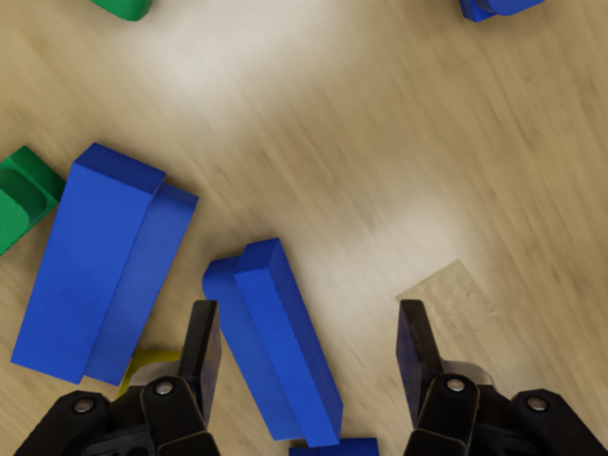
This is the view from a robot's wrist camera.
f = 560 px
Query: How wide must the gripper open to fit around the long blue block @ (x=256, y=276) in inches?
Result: 1.9 in
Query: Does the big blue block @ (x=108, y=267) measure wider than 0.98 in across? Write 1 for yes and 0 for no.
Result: 1
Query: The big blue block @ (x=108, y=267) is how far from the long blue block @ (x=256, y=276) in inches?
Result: 2.9 in
